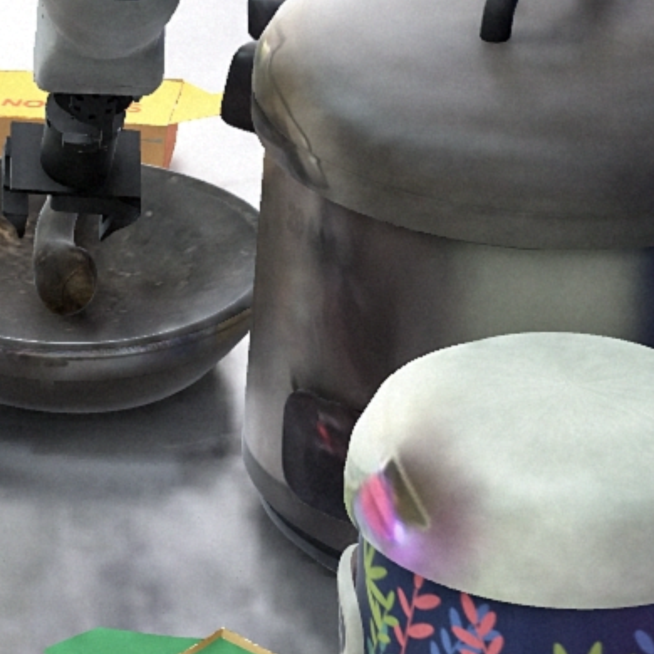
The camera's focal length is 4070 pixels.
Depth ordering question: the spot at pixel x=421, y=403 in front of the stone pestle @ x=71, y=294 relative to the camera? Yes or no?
yes
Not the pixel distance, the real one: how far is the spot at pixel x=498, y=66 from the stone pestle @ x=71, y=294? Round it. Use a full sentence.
The real-world distance between the spot at pixel x=498, y=66 and the stone pestle @ x=71, y=294 is approximately 2 feet.
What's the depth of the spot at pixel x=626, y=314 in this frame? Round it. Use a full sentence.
The depth at the spot at pixel x=626, y=314 is 9 feet.
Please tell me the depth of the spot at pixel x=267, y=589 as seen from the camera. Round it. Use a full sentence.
The spot at pixel x=267, y=589 has a depth from the camera of 10 feet.
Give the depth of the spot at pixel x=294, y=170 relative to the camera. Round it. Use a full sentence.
The depth of the spot at pixel x=294, y=170 is 9 feet.
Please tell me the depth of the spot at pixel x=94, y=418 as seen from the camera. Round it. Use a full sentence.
In this image, the depth of the spot at pixel x=94, y=418 is roughly 10 feet.
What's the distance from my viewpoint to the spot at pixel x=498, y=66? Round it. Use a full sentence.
The camera is separated from the spot at pixel x=498, y=66 by 9 feet.
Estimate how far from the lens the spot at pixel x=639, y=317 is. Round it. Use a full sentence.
From the lens, the spot at pixel x=639, y=317 is about 9 feet away.
